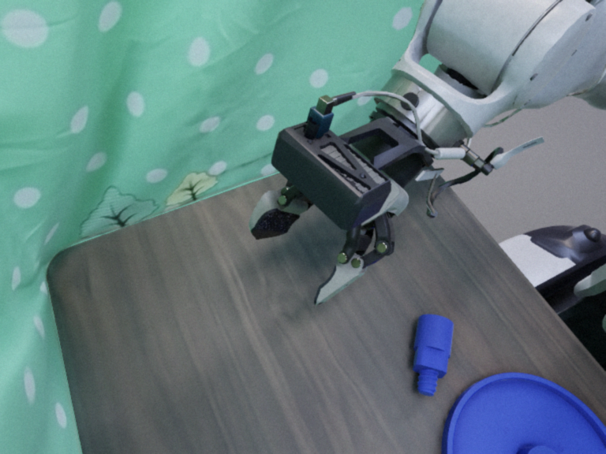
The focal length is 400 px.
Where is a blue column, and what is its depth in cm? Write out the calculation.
Position in the image: (430, 328)
Endpoints: (426, 395), (436, 315)
Span in the image = √((436 - 426)² + (395 - 315)²) = 81 px
Physical span ≈ 9.3 cm
Distance from the camera = focal length · physical span / span in the image = 400 · 9.3 / 81 = 45.9 cm
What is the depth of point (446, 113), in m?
0.278
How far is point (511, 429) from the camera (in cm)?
46.1
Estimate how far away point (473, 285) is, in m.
0.561
